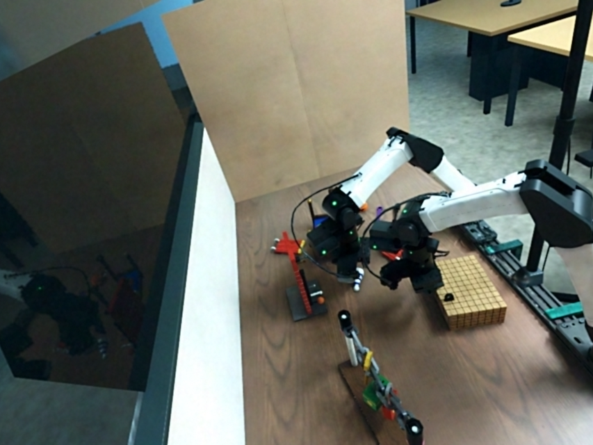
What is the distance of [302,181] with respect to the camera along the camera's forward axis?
1.608 metres

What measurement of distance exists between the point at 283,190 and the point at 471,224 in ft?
2.543

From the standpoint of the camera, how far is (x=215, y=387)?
712 millimetres

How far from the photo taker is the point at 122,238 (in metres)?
0.571

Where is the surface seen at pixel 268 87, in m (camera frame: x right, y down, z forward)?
(-0.107, -0.517, 1.354)

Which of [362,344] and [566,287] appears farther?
[566,287]

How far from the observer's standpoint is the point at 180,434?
512 millimetres

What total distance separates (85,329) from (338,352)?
65.5cm

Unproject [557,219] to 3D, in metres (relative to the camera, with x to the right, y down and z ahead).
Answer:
(0.399, -0.005, 0.567)

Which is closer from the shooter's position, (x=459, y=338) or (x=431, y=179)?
(x=459, y=338)

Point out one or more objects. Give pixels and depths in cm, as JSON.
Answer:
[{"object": "door", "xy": [310, 300], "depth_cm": 99.9}]

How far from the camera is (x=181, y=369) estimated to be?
1.896 ft

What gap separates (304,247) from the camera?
4.159 feet

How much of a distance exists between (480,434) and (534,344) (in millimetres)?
255

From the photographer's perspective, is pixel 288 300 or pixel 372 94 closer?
pixel 288 300

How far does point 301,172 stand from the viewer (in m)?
1.582

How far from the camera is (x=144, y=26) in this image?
106.8cm

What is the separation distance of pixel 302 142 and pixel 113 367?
1.203 meters
